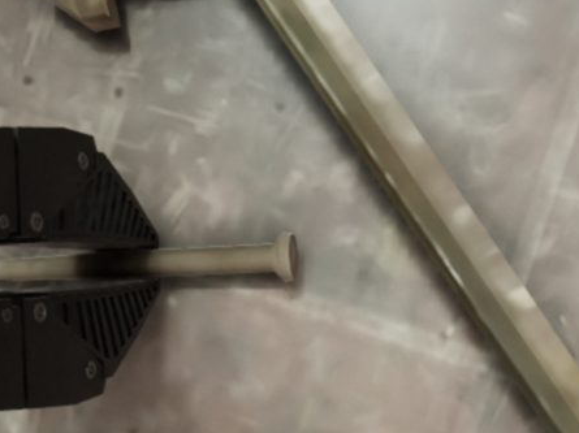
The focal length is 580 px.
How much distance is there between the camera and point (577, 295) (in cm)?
18.6

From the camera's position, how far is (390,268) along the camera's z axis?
19.7 cm

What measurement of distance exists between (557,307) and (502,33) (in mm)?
97

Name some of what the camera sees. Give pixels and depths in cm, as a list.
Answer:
- nail (223, 259): 19.3 cm

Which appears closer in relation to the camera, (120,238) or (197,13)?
(120,238)

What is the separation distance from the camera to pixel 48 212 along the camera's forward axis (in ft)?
0.478

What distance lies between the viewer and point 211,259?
0.194 metres

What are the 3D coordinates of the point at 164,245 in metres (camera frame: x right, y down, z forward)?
(-0.043, 0.011, 0.211)

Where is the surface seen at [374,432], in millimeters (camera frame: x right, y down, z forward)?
(29, 75, 195)

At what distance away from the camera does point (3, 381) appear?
12.5 centimetres

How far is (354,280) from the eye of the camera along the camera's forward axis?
0.654ft

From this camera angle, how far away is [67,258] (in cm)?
20.6

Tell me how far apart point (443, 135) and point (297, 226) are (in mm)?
60

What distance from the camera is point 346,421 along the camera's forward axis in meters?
0.197

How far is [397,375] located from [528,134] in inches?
3.74

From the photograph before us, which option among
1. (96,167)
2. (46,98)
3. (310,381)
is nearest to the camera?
(96,167)

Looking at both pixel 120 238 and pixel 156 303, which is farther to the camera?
pixel 156 303

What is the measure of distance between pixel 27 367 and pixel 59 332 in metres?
0.014
